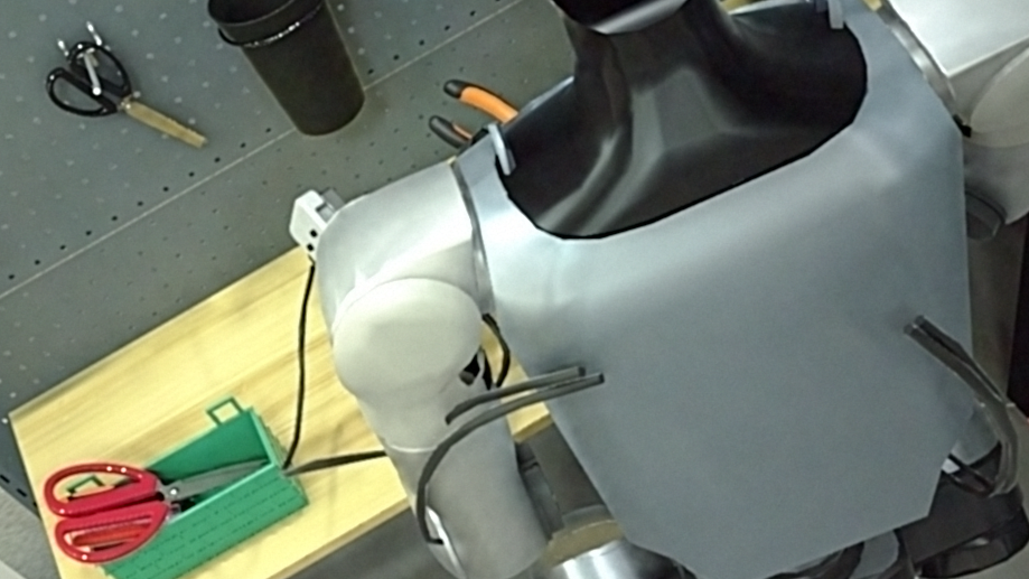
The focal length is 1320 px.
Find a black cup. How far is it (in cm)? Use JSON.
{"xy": [309, 92], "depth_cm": 95.6}
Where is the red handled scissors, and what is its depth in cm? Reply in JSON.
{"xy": [63, 526], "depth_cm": 98.6}
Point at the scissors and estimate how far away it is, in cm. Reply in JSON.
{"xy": [109, 106], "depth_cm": 99.1}
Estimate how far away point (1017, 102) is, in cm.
55.3
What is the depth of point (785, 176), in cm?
52.0
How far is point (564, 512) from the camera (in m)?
1.667
